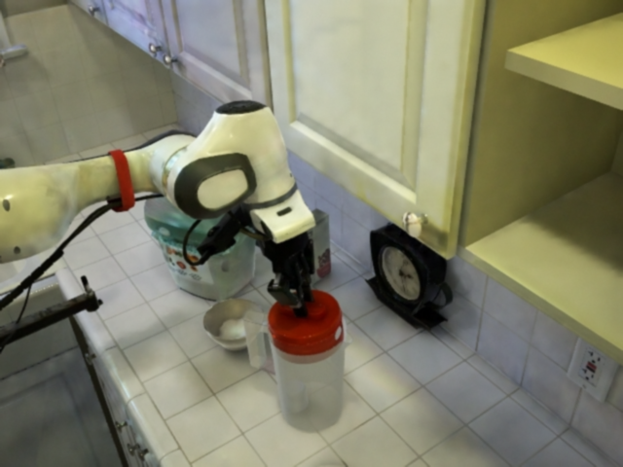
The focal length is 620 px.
Tell me the depth offset from the translucent plastic pitcher at <322, 398> to the black clock at <419, 286>.

The gap is 19.7 centimeters.

Which has the larger depth value, the red lidded container at <328, 313> or the spot at <454, 213>?

The red lidded container at <328, 313> is farther.

I want the one farther from the camera, the spot at <471, 233> or the spot at <433, 410>.

The spot at <433, 410> is the more distant one.

Tell me which of the spot at <593, 450> and the spot at <349, 305> is more distant from the lens.

The spot at <349, 305> is deeper.

Is the distance from the camera to the spot at <146, 351> greater than the distance to the spot at <506, 445>? True or false?

True

